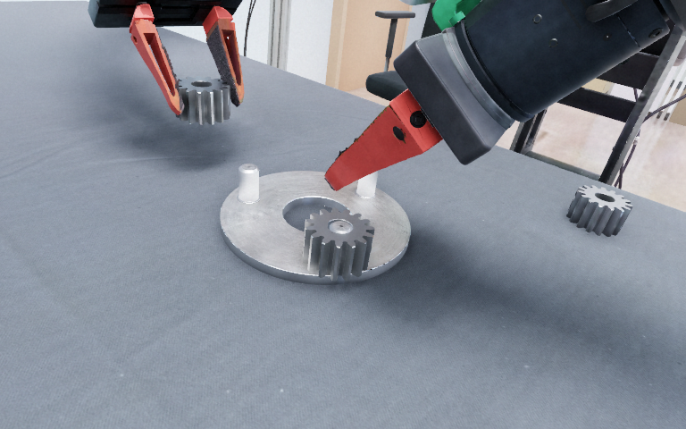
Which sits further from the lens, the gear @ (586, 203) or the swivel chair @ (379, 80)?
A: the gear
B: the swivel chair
B

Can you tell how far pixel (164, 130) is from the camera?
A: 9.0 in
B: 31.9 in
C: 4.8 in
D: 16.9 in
D

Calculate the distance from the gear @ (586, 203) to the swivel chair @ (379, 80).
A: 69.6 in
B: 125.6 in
A

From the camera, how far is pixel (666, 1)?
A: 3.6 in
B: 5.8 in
B

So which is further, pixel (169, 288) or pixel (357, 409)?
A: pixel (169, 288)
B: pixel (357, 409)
A

